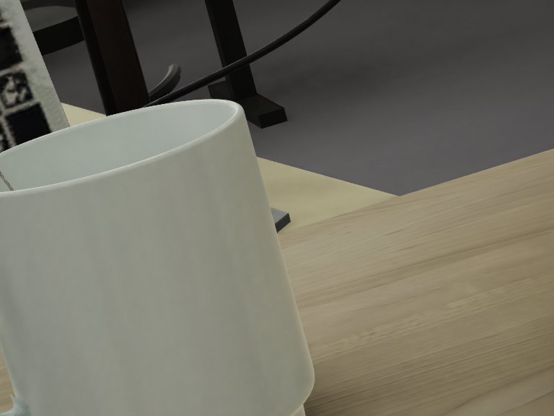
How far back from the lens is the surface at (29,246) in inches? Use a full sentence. Looking through the camera, the surface at (29,246) is about 22.0 in away.
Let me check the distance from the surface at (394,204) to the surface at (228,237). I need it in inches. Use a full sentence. Taking depth into account, the surface at (394,204) and the surface at (228,237) are 10.5 in apart.
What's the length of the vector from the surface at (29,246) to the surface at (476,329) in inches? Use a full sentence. The surface at (29,246) and the surface at (476,329) sit about 6.1 in from each other.
